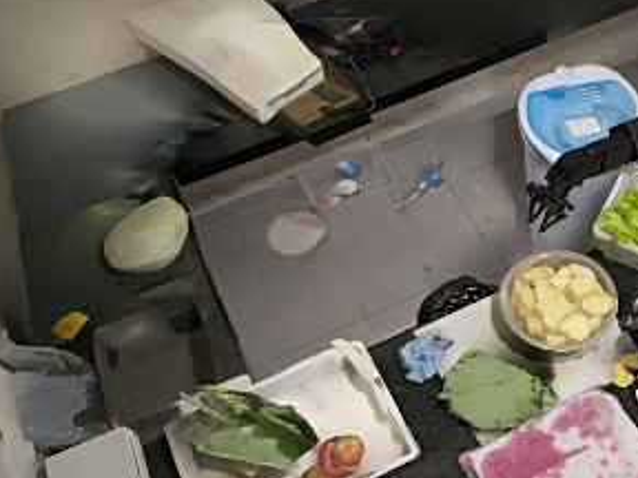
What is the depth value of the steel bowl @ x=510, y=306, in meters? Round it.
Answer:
About 1.8 m from the camera.
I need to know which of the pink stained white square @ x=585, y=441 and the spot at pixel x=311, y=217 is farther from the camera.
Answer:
The farther one is the spot at pixel x=311, y=217.
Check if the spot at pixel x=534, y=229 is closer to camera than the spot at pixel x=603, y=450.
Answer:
Nope
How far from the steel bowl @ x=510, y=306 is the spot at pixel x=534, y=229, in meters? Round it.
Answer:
1.2 m
